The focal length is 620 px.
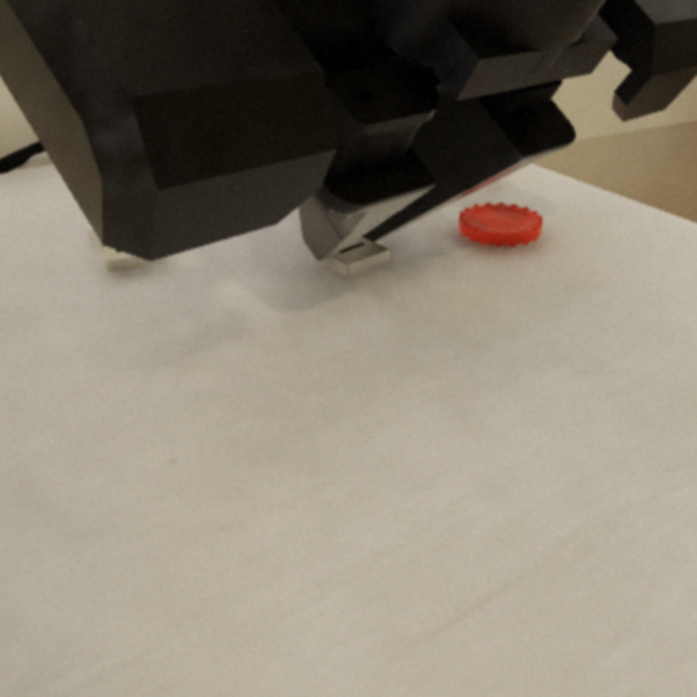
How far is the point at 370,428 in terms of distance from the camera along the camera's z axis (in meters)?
0.145

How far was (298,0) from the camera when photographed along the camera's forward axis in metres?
0.124

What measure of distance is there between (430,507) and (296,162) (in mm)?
70

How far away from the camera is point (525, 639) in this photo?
0.098m

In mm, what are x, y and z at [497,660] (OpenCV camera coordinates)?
(24, 50, 95)

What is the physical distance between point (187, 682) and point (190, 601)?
0.58 inches

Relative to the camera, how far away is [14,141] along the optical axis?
36.4 cm

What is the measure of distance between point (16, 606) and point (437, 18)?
13.2 cm

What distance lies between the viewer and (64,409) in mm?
158

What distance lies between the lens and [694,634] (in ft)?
0.314

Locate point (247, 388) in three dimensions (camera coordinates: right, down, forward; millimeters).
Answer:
(-25, 10, 162)

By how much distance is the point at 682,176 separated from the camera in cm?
63.4

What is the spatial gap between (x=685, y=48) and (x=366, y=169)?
0.107m

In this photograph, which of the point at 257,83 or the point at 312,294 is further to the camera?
the point at 312,294

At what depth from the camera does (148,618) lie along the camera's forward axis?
0.107m

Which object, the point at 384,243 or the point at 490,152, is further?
the point at 384,243

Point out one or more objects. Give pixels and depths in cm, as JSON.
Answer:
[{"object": "red disc", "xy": [484, 219], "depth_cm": 23.8}]

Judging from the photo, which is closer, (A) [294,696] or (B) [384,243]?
(A) [294,696]
